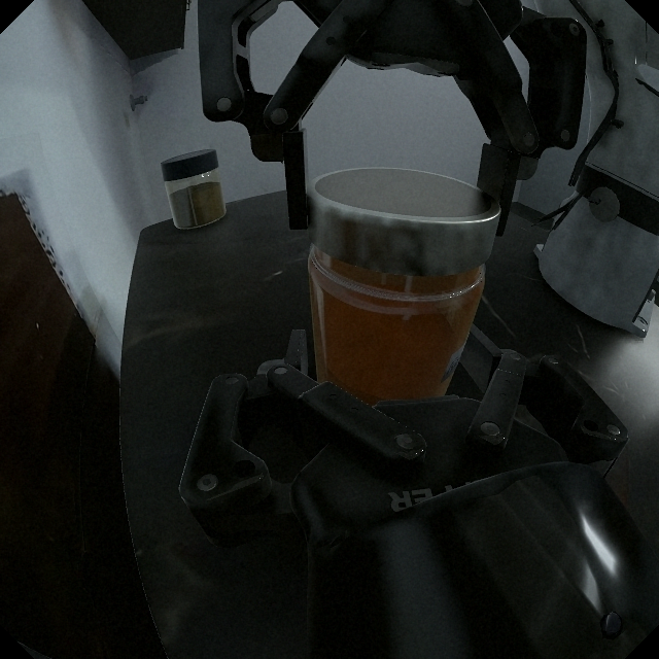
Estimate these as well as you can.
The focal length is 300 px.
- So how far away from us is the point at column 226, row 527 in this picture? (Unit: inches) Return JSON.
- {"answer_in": 2.6}
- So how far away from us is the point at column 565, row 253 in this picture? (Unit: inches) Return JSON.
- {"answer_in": 9.7}
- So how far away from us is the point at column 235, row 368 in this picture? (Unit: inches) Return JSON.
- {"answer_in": 8.0}
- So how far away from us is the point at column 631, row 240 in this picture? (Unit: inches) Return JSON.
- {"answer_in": 6.9}
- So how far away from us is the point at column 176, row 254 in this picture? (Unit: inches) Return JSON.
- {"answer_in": 13.6}
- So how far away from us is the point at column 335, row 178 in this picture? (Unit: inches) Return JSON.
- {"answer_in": 4.6}
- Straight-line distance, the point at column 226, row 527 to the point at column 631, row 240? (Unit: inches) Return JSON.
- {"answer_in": 14.0}
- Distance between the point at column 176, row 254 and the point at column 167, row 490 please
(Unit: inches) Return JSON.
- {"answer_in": 11.7}
